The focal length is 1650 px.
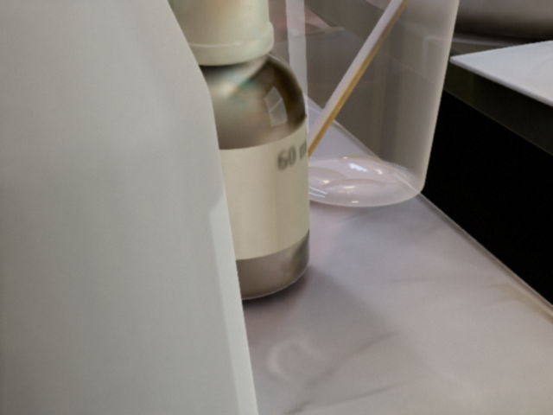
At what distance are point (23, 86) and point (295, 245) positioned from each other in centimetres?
18.8

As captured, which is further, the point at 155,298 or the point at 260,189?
the point at 260,189

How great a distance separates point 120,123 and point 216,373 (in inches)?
1.98

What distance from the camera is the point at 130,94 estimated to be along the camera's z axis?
26.7 cm

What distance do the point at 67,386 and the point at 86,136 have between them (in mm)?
42

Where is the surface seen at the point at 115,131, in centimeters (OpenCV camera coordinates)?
(-2.6, -1.2, 26.4)

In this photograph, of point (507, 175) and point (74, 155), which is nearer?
point (74, 155)

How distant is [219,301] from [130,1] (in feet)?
0.18

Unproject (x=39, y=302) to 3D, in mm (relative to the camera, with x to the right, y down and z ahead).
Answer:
(-38, 15, 265)

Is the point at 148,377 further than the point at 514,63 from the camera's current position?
No

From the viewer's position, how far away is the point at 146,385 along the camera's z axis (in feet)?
0.91

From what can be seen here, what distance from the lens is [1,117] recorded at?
0.26 meters

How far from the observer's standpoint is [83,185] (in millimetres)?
262

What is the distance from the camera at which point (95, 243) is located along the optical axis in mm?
265

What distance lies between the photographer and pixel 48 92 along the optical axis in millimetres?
260

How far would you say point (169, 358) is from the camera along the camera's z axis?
0.912ft

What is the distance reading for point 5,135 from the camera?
0.26 m

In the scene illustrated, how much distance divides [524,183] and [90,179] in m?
0.43

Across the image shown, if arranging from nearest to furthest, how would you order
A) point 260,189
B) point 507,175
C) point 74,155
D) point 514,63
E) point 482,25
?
point 74,155, point 260,189, point 514,63, point 482,25, point 507,175

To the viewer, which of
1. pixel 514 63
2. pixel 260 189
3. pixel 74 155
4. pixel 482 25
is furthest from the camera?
pixel 482 25

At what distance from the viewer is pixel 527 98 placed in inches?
19.82

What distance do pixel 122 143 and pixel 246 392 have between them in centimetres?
6.0

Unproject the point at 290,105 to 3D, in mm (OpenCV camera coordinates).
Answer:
(4, -26, 424)
